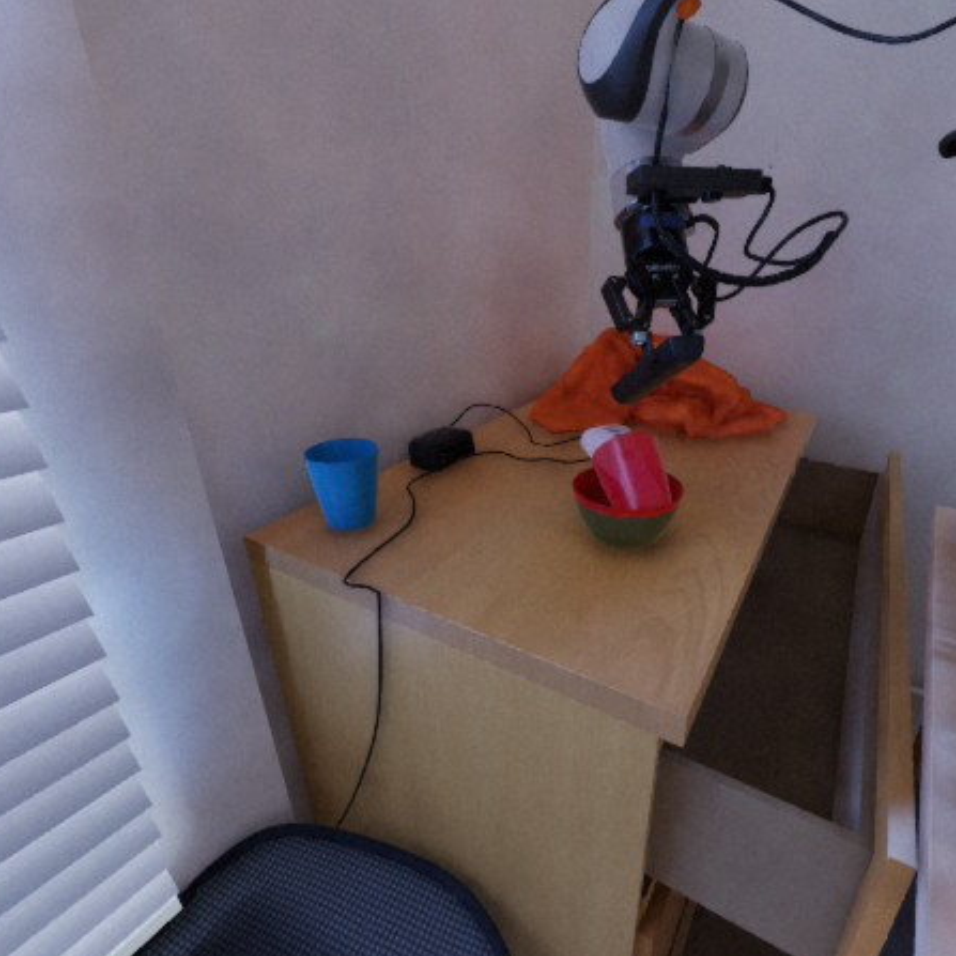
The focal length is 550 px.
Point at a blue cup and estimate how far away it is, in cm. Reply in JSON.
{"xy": [336, 469], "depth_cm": 56.4}
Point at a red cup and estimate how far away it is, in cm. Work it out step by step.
Pixel: (627, 488)
Opposite edges: (620, 436), (640, 508)
Apparent span = √((640 - 620)² + (508 - 436)²) = 75 px
Actual span ≈ 8.0 cm
Distance = focal length × actual span / apparent span = 550 × 8.0 / 75 = 58.7 cm
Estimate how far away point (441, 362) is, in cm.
87.3
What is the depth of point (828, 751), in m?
0.614
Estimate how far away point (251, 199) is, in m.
0.569
